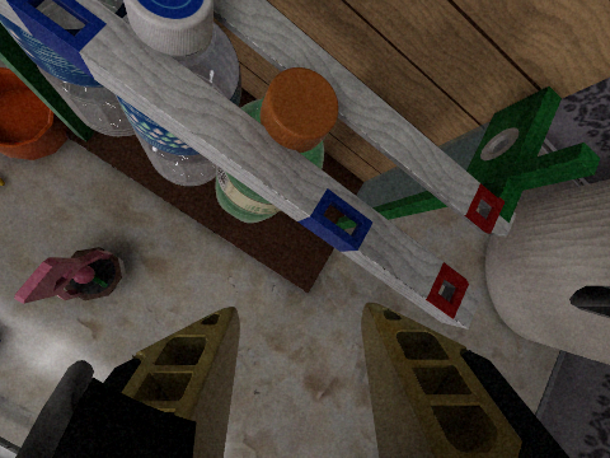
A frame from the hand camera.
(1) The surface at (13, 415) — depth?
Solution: That's 27.0 centimetres.
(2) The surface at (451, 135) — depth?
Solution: That's 25.6 centimetres.
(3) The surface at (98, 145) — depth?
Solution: That's 30.4 centimetres.
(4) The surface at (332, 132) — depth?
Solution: That's 34.1 centimetres.
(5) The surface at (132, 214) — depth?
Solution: That's 31.6 centimetres.
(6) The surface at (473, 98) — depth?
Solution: That's 21.7 centimetres.
